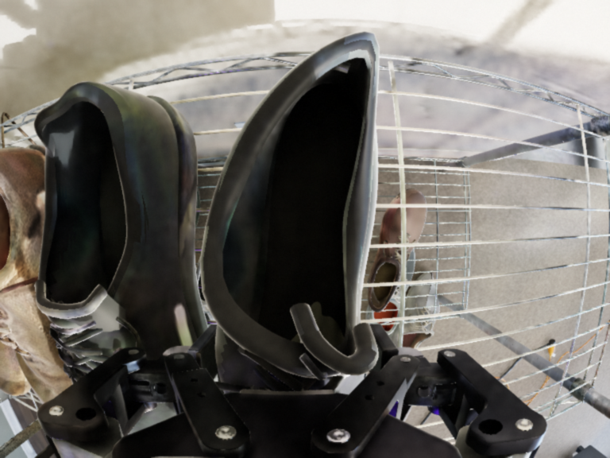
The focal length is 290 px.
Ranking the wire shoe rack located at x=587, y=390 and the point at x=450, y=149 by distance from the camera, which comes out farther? the point at x=450, y=149
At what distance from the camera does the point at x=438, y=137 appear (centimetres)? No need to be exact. 59 centimetres
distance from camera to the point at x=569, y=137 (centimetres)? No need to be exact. 29 centimetres
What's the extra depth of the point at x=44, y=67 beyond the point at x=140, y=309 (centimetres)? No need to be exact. 3 centimetres
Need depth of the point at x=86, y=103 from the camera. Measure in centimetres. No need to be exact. 12 centimetres
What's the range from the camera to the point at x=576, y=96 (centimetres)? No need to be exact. 27 centimetres
